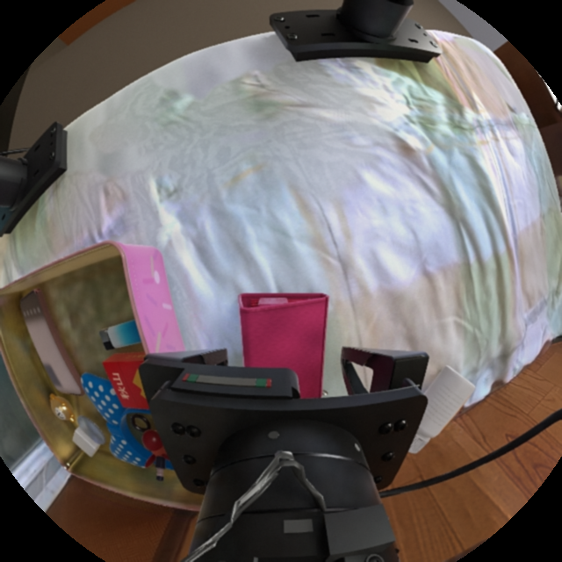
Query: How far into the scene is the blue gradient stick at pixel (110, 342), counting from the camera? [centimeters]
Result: About 17.6 cm
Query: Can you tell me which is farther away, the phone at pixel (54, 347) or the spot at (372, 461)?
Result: The phone at pixel (54, 347)
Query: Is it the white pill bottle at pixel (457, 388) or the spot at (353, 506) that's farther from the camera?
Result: The white pill bottle at pixel (457, 388)
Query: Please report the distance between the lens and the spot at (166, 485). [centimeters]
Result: About 18.3 cm
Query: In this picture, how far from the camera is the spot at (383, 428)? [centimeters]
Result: About 6.3 cm
